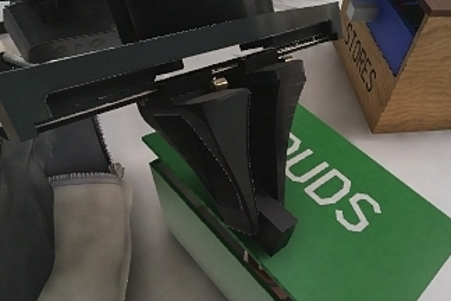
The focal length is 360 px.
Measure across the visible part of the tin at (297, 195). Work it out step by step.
True size ≈ 13.9 cm
Edges: (223, 293), (342, 136)
Apparent size = √((342 - 223)² + (293 - 136)²) = 197 px
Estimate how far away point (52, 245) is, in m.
0.26
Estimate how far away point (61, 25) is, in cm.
17.1
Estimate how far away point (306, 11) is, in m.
0.16
